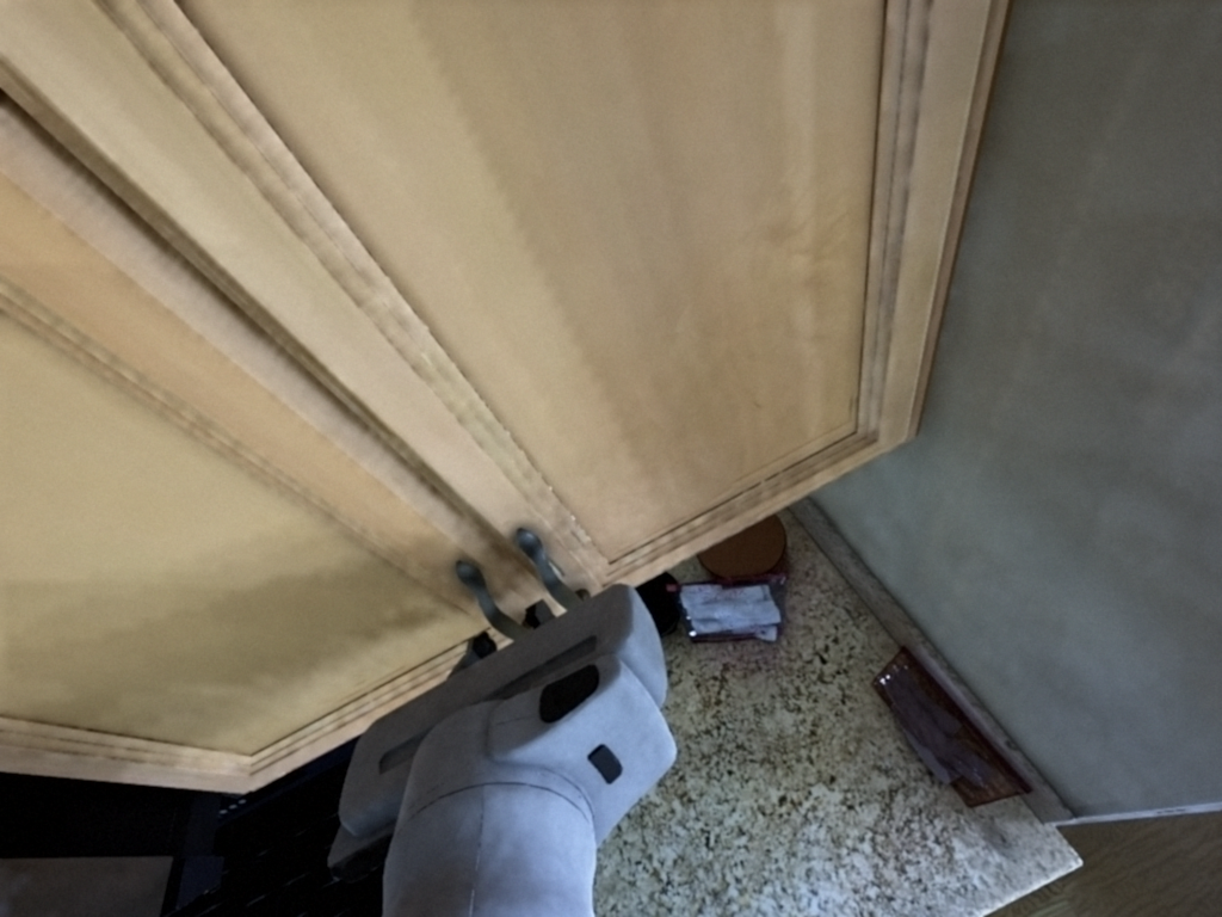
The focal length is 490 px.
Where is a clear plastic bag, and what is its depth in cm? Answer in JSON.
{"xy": [716, 613], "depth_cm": 84.4}
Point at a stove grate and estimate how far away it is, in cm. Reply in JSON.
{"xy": [279, 872], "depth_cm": 86.7}
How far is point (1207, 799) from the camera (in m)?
0.369
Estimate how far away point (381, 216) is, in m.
0.196
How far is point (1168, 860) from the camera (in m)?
1.148
